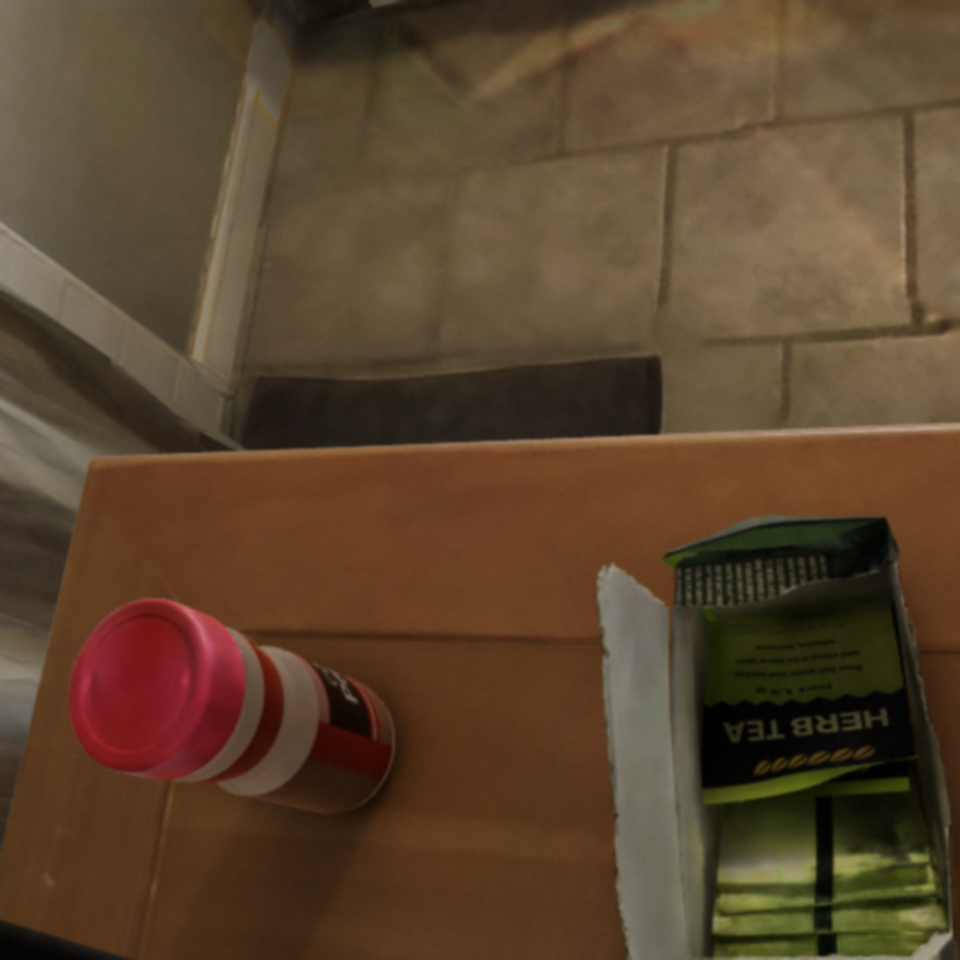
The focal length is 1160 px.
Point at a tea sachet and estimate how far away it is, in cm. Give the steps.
Location: (845, 678)
Opposite edges: (703, 714), (902, 686)
Span in the image = √((902 − 703)² + (714 − 686)²) = 201 px
Real span ≈ 6.5 cm
Distance from the camera = focal length × real span ÷ span in the image = 1160 × 6.5 ÷ 201 = 37.5 cm
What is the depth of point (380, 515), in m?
0.49
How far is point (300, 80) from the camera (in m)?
1.86
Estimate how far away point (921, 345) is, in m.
1.36
